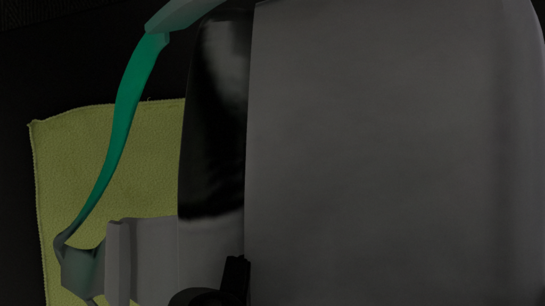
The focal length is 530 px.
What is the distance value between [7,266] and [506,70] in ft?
1.443

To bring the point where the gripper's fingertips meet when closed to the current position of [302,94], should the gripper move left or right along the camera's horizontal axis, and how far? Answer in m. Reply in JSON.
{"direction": "left", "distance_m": 0.024}

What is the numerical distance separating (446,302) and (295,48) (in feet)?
0.261

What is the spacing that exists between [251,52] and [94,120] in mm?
310

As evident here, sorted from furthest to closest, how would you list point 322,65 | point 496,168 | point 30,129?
point 30,129 → point 322,65 → point 496,168

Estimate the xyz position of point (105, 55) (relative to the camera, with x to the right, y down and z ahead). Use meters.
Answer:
(-0.138, -0.081, 0.435)

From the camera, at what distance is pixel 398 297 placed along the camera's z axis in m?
0.132

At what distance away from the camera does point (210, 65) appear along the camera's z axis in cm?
15.9

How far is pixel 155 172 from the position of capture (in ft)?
1.448

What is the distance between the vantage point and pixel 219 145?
0.149 m

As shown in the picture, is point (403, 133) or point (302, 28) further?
point (302, 28)

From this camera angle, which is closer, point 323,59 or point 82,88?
point 323,59

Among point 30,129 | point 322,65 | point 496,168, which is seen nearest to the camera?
point 496,168

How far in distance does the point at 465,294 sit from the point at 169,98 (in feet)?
1.144

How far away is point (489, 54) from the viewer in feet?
0.419

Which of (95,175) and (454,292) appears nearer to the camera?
(454,292)

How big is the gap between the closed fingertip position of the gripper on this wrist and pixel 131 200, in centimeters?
30.7

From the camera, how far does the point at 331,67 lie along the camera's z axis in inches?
5.68

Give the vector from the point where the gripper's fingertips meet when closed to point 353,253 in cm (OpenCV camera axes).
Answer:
(-1.1, -0.6, -3.5)

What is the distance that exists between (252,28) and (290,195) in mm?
62

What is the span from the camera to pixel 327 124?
141mm

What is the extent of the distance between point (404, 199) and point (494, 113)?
0.097ft

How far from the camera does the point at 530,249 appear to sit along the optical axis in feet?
0.413

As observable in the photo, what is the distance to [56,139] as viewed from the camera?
0.434 metres

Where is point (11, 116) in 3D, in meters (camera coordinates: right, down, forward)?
(-0.216, -0.031, 0.435)

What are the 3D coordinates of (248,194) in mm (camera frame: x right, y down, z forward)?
(-7, 11, 145)

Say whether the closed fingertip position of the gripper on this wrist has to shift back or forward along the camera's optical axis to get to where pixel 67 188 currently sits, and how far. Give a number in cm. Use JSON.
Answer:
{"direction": "forward", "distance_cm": 26.7}
